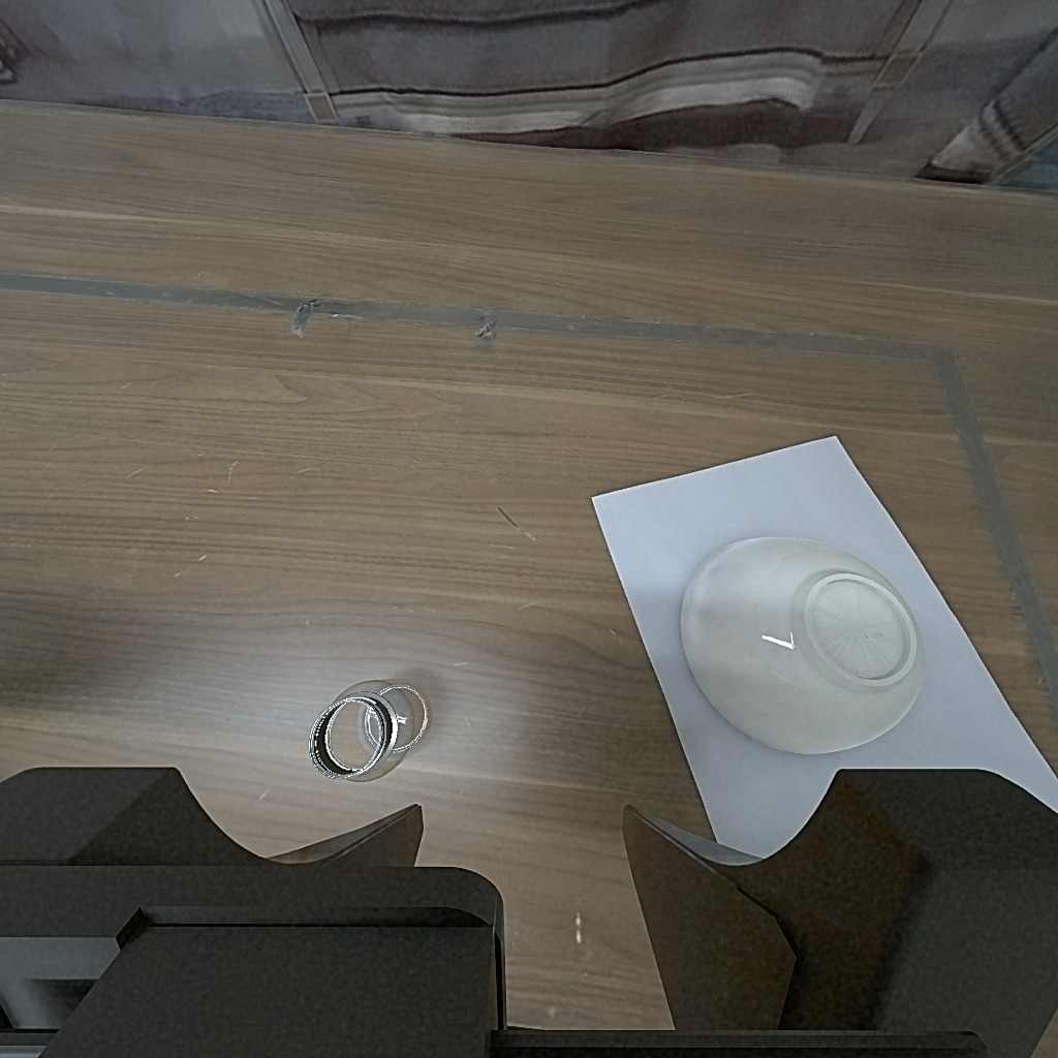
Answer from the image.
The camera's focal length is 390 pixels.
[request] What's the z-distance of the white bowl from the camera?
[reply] about 8.1 inches
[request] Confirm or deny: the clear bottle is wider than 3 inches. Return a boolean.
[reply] false
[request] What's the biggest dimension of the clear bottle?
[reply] about 2.8 inches
